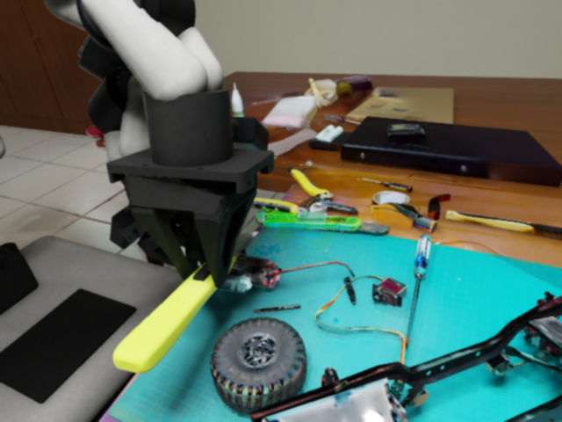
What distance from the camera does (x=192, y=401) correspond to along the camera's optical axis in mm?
308

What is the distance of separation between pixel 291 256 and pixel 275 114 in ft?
1.630

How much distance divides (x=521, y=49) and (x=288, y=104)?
1.106 metres

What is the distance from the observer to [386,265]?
424 millimetres

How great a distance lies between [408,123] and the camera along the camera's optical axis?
0.733 m

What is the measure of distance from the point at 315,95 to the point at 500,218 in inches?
23.40

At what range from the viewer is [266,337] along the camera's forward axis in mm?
321

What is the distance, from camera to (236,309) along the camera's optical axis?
0.387 meters

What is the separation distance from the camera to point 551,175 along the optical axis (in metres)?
0.549

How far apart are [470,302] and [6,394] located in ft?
2.159

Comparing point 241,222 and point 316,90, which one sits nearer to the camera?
point 241,222

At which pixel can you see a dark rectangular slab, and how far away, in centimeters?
(484, 144), 62.7 centimeters

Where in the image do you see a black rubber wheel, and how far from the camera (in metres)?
(274,367), 0.293 metres

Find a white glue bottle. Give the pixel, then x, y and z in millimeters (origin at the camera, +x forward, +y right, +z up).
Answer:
(235,97), at (874, -100, 252)

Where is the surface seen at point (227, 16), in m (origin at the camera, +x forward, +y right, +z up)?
(1.903, -0.256, 0.938)

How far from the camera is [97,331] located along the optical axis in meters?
0.675

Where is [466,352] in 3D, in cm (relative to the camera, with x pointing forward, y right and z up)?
(26.7, 12.5, -9.5)

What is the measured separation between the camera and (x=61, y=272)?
0.837 metres

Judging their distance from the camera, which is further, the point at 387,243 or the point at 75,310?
the point at 75,310

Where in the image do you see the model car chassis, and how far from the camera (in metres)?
[362, 405], 0.230 metres

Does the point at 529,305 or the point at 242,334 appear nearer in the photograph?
the point at 242,334
